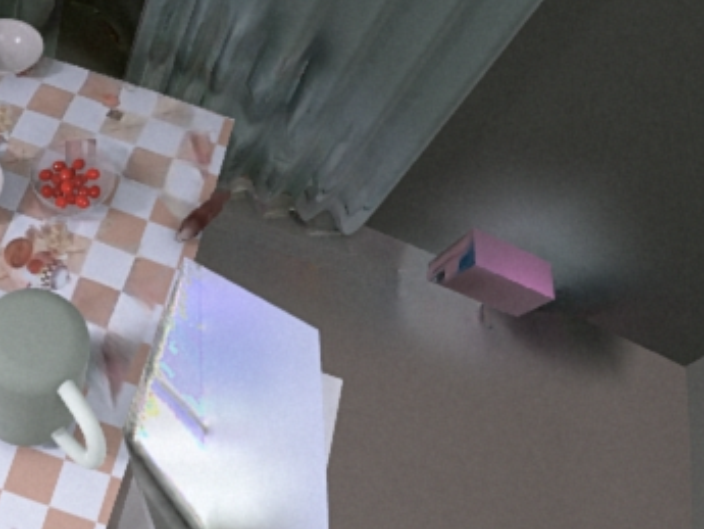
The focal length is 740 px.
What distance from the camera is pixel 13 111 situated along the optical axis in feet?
3.69

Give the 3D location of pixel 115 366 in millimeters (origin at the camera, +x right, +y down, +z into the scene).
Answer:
(-330, 144, 994)

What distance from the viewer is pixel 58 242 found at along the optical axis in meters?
1.05

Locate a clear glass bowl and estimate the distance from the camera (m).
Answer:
(76, 152), 1.102 m

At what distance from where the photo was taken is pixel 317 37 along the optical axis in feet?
5.17

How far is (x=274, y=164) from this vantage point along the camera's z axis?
1.85m

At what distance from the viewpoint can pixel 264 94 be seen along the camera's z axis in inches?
64.73

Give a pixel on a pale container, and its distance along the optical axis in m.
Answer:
(41, 405), 0.765 m

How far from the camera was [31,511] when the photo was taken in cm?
84.4

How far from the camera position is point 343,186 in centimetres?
195.5

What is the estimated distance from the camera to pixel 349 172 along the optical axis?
1.90 meters

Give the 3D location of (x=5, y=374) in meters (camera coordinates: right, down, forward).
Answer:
(-0.366, 0.117, 0.719)

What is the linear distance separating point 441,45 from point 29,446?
1.15m
